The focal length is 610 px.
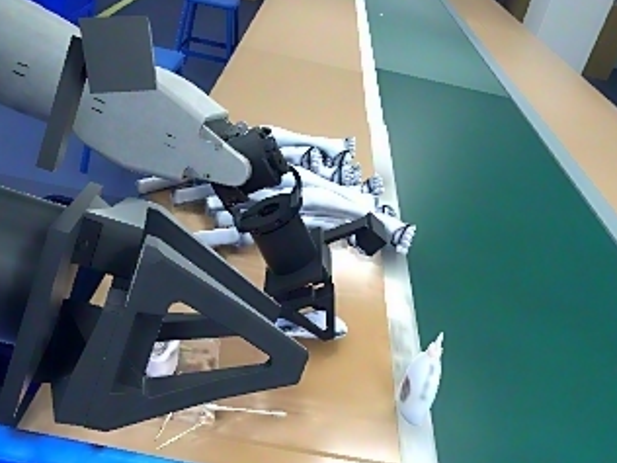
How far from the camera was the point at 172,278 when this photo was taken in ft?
0.655

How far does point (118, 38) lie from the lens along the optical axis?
0.209 metres

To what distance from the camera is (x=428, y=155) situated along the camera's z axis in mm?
1317

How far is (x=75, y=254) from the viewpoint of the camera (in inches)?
8.89

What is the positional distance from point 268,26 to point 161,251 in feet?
6.269

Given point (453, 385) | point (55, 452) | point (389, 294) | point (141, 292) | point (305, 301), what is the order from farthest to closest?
point (389, 294) → point (453, 385) → point (305, 301) → point (55, 452) → point (141, 292)

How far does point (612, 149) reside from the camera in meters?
1.614

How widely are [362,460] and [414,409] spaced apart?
0.078 m

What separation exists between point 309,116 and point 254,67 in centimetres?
31.2

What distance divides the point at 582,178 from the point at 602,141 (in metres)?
0.364

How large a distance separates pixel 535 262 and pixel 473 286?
16.8 centimetres

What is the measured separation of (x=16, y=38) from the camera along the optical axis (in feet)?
1.861

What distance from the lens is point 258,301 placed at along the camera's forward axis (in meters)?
0.293

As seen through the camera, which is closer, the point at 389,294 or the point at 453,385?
the point at 453,385

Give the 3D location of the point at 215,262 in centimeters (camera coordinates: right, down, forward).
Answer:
(-4.3, 1.6, 28.5)

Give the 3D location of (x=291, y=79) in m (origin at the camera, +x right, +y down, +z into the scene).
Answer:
(-0.038, -0.380, 1.568)

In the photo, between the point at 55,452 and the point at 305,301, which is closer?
the point at 55,452

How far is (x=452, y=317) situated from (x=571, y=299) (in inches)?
9.08

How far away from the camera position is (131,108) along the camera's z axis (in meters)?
0.567

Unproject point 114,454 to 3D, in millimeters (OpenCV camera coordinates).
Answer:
(-117, 136, 363)

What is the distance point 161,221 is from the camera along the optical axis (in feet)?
0.911

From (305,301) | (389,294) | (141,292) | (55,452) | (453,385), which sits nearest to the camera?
(141,292)
